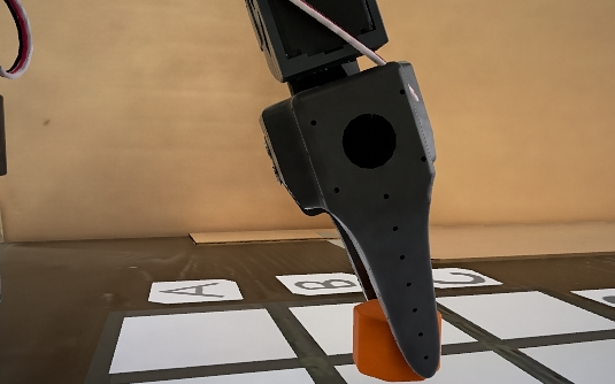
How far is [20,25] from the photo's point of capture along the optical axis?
8.45 inches

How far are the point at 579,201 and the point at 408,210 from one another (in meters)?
0.693

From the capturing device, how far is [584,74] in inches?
29.22

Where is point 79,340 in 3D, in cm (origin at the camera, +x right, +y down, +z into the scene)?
(-12.4, 8.1, 30.4)

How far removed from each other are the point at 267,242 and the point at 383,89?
47.1cm

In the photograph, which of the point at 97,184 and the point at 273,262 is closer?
the point at 273,262

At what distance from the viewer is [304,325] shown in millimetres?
329

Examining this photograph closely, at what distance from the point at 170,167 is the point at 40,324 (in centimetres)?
33.1

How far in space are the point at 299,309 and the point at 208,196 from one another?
324 millimetres

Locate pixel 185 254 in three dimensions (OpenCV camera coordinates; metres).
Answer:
(-0.118, 0.061, 0.544)

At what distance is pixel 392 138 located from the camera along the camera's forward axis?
0.155m

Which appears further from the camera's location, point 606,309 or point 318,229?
point 318,229

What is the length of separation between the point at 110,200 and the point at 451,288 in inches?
15.62

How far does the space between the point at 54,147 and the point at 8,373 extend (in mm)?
402

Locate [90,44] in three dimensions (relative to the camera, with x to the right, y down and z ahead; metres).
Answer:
(-0.238, -0.162, 0.615)

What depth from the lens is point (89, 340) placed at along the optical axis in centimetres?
30.4

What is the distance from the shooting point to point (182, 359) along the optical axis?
27.7 cm

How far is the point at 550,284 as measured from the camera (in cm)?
43.1

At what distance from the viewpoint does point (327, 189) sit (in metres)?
0.151

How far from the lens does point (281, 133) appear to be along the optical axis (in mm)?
163

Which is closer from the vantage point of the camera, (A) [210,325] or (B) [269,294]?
(A) [210,325]

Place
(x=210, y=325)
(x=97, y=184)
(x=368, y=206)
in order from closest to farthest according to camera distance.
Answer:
(x=368, y=206) < (x=210, y=325) < (x=97, y=184)

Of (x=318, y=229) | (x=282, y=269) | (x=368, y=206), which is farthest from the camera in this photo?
(x=318, y=229)
